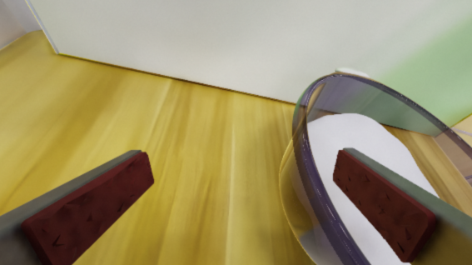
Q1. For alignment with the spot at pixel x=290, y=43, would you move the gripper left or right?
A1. Right

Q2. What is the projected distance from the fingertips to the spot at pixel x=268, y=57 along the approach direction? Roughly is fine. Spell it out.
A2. Thirty-two centimetres

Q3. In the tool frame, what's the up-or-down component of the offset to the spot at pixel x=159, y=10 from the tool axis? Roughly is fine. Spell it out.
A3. Up: fifteen centimetres

